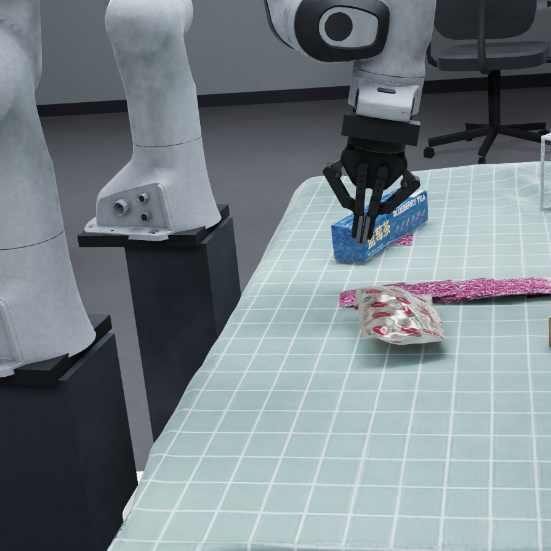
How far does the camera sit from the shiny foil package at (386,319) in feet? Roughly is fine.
4ft

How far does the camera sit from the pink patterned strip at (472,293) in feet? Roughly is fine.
4ft

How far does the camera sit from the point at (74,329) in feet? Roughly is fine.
4ft

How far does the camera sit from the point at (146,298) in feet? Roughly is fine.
6ft

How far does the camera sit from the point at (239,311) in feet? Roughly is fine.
4ft

